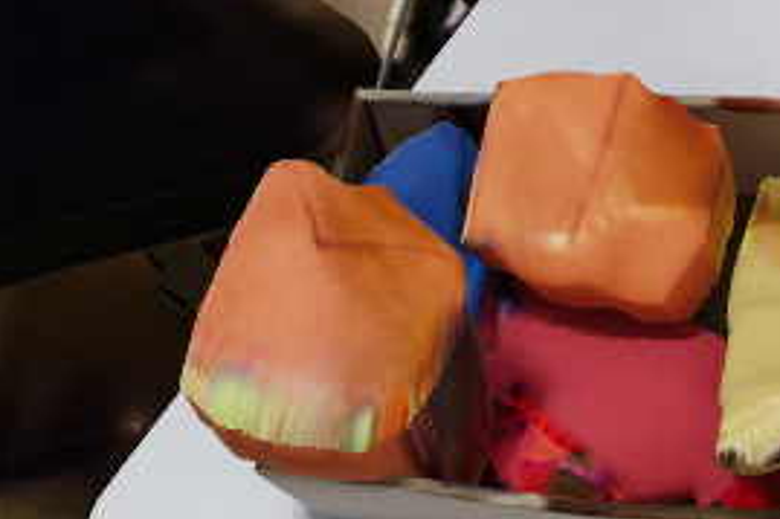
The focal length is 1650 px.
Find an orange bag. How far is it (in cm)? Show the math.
Location: (561, 195)
Endpoints: (475, 165), (733, 216)
Size in pixels = sqrt((733 - 475)^2 + (216 - 165)^2) = 263 px
Real size ≈ 9.4 cm
Depth = focal length * real size / size in pixels = 1650 * 9.4 / 263 = 59.0 cm
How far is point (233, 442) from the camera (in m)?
0.535
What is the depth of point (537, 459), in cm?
54.9
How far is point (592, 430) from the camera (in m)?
0.548
